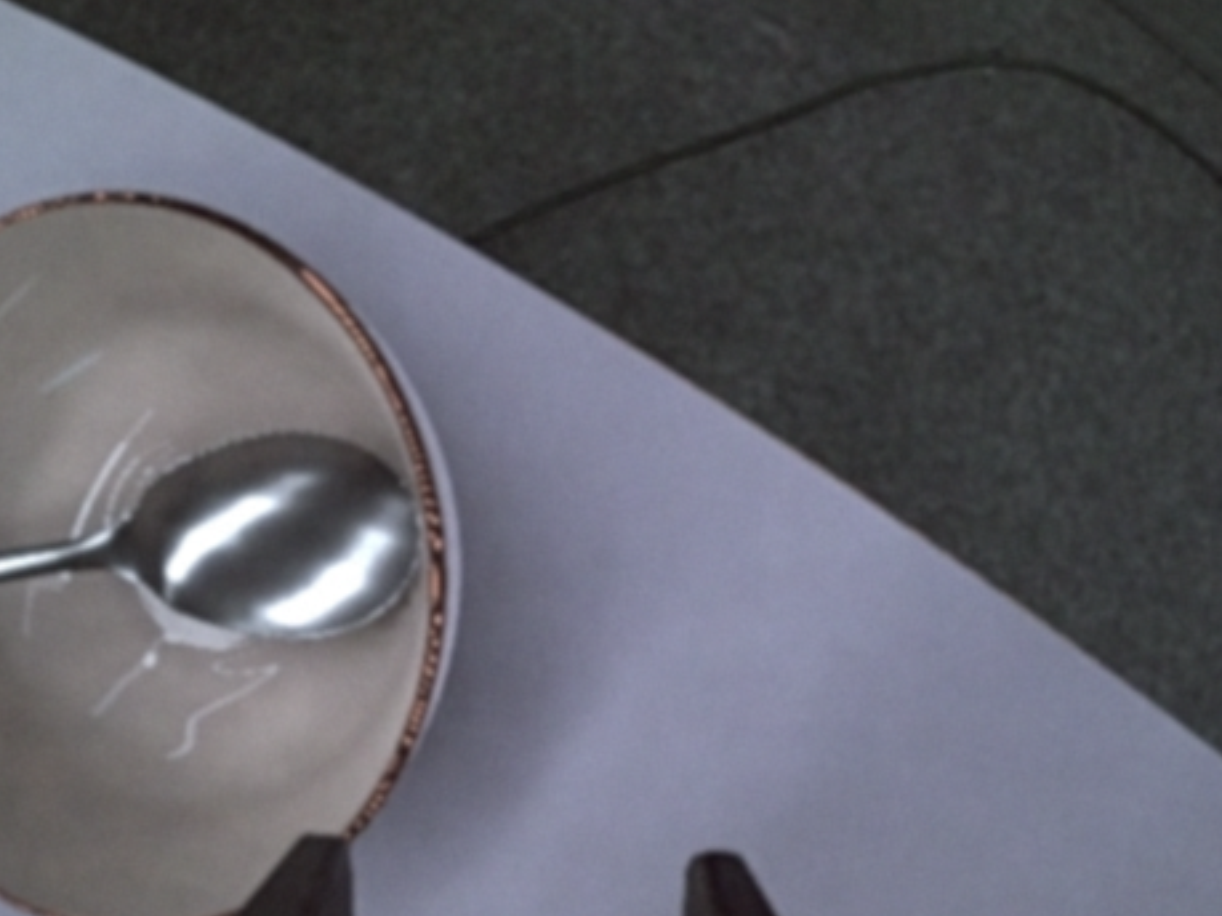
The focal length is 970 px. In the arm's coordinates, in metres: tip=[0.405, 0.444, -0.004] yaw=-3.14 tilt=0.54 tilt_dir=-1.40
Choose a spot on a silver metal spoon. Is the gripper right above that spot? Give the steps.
Silver metal spoon: at (296, 504)
Going straight down, the gripper lands at: (570, 700)
Error right in the picture ≈ -0.049 m
Error up in the picture ≈ 0.036 m
Picture right, in the arm's axes = (cos(yaw), sin(yaw)) = (cos(-3.14), sin(-3.14)) = (-1.000, -0.002)
Picture up, in the arm's axes = (-sin(yaw), cos(yaw)) = (0.002, -1.000)
Move = error right × picture right + error up × picture up = -0.049 × (-1.000, -0.002) + 0.036 × (0.002, -1.000) = (0.049, -0.036) m
New position = tip + move = (0.405, 0.444) + (0.049, -0.036) = (0.454, 0.408) m
Length of the move = √(0.049² + (-0.036)²) = 0.061 m
Lined up (within 0.02 m)? 0.061 ≥ 0.02, so no
